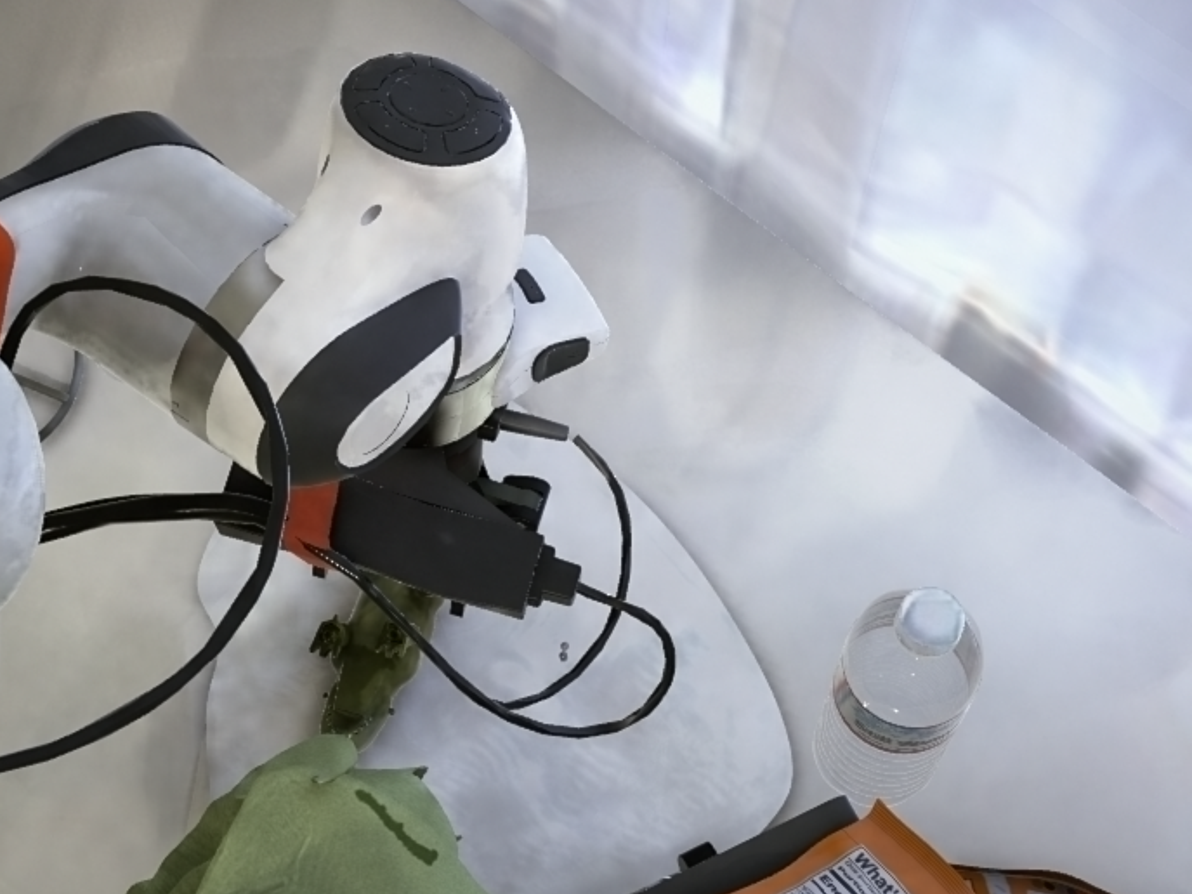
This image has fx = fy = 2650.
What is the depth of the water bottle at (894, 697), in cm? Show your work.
True size: about 6.2 cm
Edge pixels: (834, 671), (959, 725)
Apparent size = sqrt((959 - 834)^2 + (725 - 671)^2) = 136 px
Depth = focal length * true size / apparent size = 2650 * 6.2 / 136 = 120.8 cm
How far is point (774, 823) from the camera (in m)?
1.328
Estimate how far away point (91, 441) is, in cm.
140.2
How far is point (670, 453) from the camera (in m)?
1.403
